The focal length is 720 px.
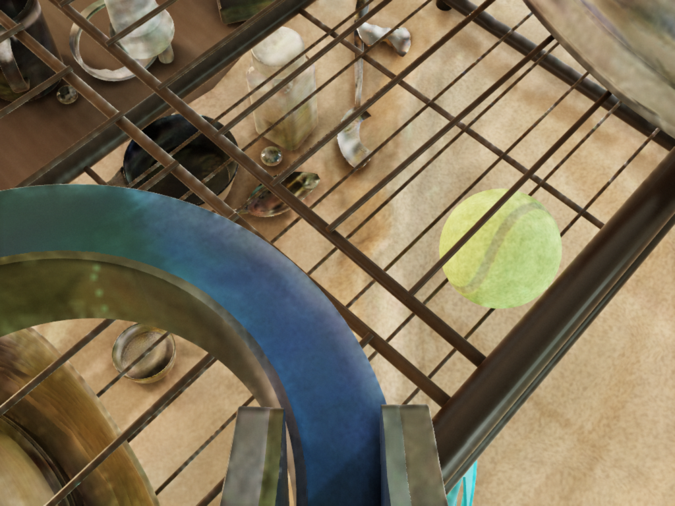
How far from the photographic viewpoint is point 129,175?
1.893 ft

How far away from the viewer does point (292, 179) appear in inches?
23.60

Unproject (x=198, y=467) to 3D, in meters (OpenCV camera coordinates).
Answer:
(-0.096, 0.148, 0.497)

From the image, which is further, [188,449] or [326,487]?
[188,449]

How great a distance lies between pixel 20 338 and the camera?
1.161ft

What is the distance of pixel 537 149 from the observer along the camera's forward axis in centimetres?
62.6

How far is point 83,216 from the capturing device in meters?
0.127

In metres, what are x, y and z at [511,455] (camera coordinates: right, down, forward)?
(0.122, 0.141, 0.504)

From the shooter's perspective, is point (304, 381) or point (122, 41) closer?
point (304, 381)

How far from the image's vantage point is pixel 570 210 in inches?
23.57

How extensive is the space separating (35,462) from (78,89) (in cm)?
18.5

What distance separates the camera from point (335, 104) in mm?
649

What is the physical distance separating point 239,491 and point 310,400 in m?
0.024

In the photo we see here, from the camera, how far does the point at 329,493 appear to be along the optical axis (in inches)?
4.13

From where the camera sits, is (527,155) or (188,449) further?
(527,155)

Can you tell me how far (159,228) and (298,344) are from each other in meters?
0.033

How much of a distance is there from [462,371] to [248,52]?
0.354 m

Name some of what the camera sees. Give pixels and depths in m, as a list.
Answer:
- black metal rack [540,331]: 0.209 m
